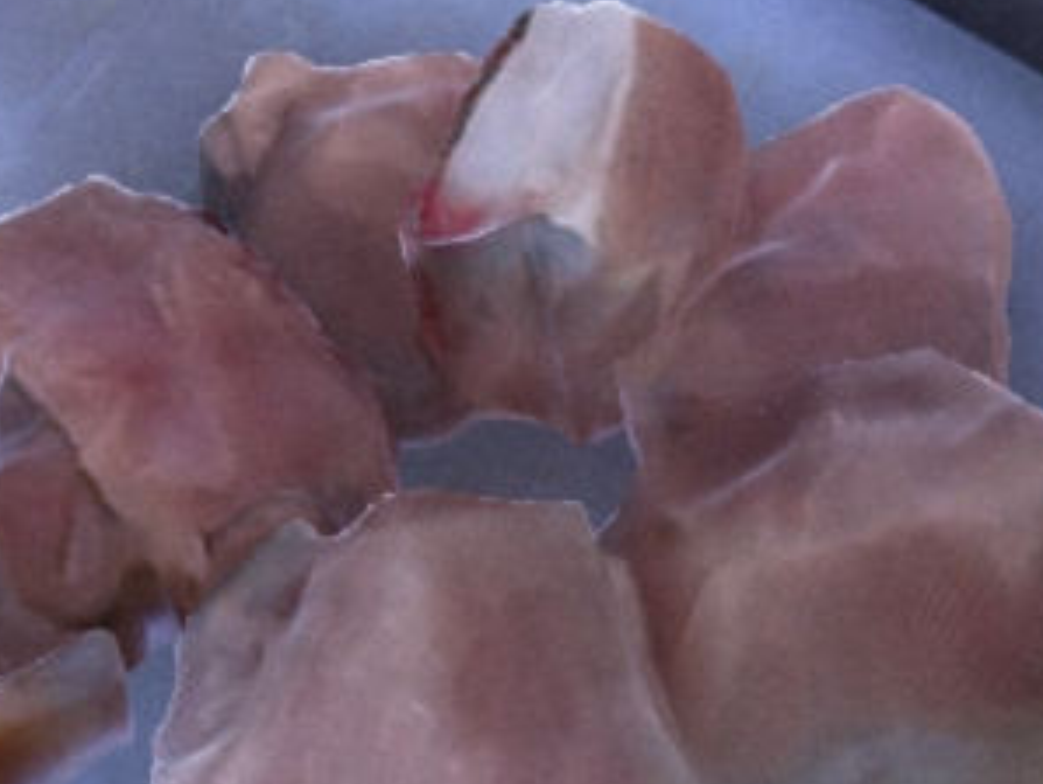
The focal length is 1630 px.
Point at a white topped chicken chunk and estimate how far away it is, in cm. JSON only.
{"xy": [551, 138], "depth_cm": 12.6}
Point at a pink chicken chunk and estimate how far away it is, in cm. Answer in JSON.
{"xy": [120, 316], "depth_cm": 12.8}
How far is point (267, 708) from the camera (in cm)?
10.5
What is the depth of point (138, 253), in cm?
13.5
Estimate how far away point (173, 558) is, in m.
0.115
